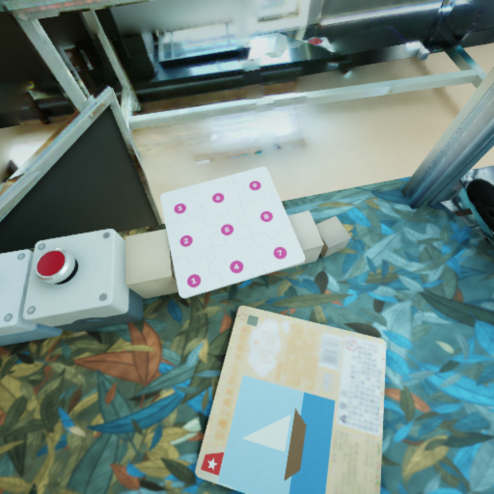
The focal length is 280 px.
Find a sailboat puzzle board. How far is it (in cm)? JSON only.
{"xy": [265, 426], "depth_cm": 24.1}
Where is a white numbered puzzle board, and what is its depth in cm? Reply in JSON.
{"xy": [218, 228], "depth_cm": 27.5}
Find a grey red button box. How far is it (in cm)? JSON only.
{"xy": [75, 266], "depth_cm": 24.2}
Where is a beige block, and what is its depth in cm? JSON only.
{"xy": [150, 270], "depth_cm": 26.2}
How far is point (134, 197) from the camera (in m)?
0.904
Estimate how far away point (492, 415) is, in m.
0.242
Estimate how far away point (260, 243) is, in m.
0.266
